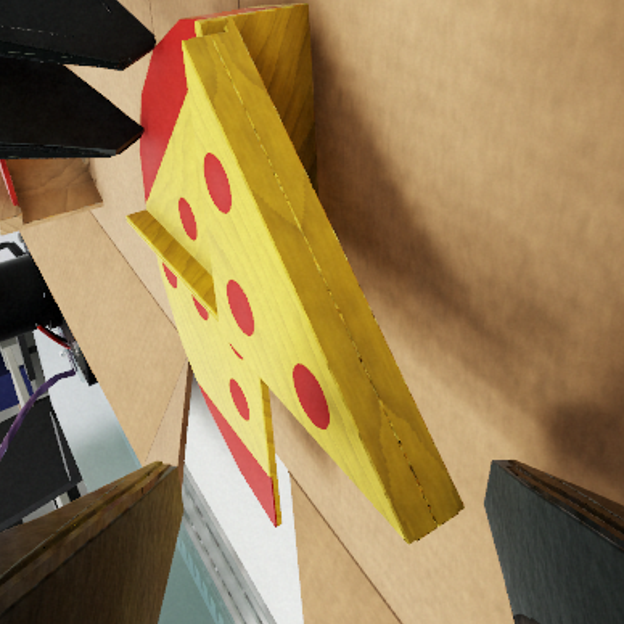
Q1. Estimate the distance between the camera and the surface at x=578, y=410. Answer in centimeters.
A1. 11.3

Q2. Estimate the distance between the camera and the surface at x=354, y=319. Answer in centimeters.
A2. 11.9

Q3. Estimate the distance between the camera and the toy at pixel x=262, y=267. Answer in centimeters.
A3. 12.5

Q4. Estimate the distance between the camera and the surface at x=47, y=266. Answer in centimeters.
A4. 43.3

